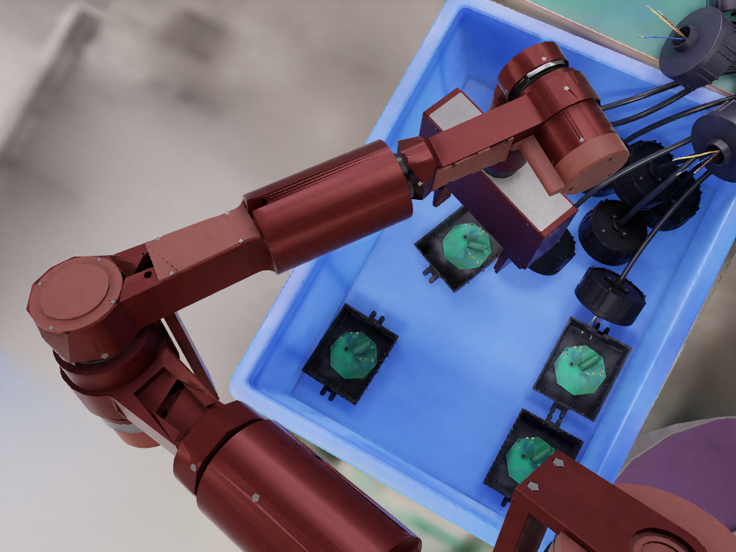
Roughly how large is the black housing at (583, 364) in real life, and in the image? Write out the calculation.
Physical size ≈ 9.8 cm
Edge pixels: (560, 410), (601, 332)
Apparent size = √((601 − 560)² + (410 − 332)²) = 88 px
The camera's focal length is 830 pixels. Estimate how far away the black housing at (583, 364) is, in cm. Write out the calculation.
Distance from the camera = focal length × physical size / apparent size = 830 × 9.8 / 88 = 92.4 cm
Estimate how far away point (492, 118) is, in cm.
58.7
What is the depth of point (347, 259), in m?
0.913
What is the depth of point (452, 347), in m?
0.943
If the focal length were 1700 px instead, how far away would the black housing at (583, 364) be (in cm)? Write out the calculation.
Distance from the camera = focal length × physical size / apparent size = 1700 × 9.8 / 88 = 189.3 cm
